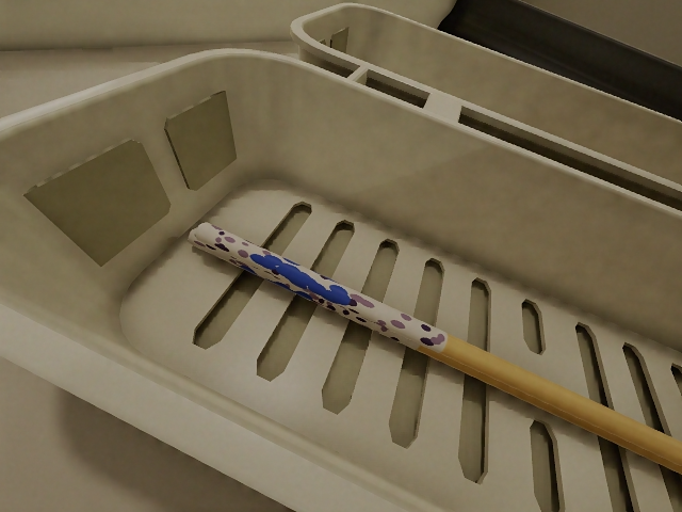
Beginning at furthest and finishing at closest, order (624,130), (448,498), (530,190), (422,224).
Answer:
(624,130) → (422,224) → (530,190) → (448,498)

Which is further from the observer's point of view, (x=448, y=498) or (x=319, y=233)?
(x=319, y=233)

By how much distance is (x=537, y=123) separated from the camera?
164 millimetres

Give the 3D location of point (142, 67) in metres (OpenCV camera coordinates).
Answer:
(-0.115, -0.109, 0.156)

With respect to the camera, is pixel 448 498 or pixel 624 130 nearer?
pixel 448 498

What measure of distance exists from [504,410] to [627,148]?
180 millimetres

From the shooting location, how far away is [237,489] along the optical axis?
6.0 cm

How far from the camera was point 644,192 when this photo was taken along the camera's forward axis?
0.096m

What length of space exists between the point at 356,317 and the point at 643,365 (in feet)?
0.359

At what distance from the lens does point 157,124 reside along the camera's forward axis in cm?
6.8

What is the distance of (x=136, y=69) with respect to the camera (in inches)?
6.03

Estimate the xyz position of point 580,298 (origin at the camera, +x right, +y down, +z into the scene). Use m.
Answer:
(0.093, 0.016, 0.104)

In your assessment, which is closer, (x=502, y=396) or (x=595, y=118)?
(x=502, y=396)

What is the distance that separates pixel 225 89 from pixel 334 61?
0.137ft

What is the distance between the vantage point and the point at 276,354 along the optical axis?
7.7 cm

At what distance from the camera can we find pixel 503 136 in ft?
0.325

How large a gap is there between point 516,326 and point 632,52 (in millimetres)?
345

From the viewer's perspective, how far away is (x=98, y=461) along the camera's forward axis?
5.8 centimetres

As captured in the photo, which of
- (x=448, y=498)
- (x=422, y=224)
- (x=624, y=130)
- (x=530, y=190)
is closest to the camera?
(x=448, y=498)

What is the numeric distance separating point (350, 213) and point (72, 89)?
15.0 cm

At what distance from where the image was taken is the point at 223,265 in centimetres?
8.6

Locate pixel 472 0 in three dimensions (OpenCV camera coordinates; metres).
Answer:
(0.158, -0.306, 0.322)

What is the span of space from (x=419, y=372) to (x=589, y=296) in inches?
3.01
